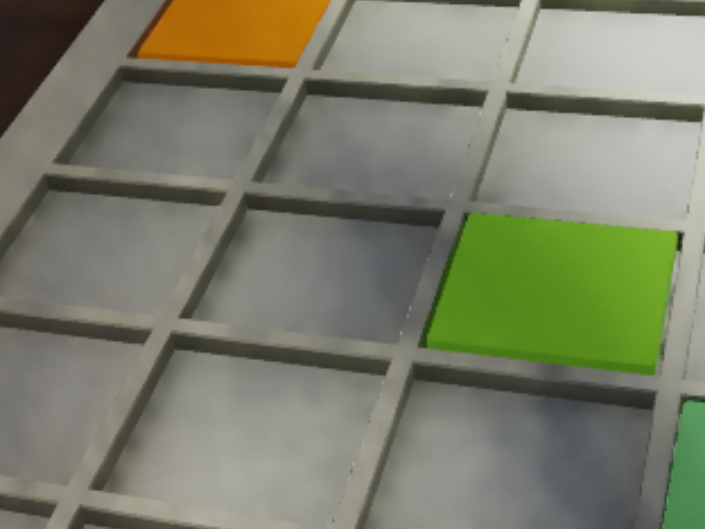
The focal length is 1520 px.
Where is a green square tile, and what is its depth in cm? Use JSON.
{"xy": [491, 308], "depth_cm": 18.0}
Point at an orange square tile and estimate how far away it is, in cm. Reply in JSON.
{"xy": [274, 10], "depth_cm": 24.2}
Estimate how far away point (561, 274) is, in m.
0.18
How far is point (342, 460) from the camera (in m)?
0.17
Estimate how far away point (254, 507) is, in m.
0.16
